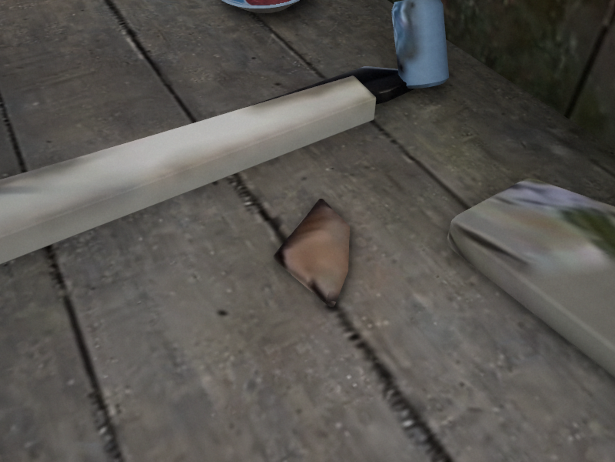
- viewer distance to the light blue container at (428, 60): 51cm
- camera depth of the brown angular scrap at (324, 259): 38cm
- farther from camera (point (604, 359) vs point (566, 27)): point (566, 27)
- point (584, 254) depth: 37cm
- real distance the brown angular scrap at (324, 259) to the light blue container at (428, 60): 24cm
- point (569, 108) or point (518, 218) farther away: point (569, 108)
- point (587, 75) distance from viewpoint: 48cm
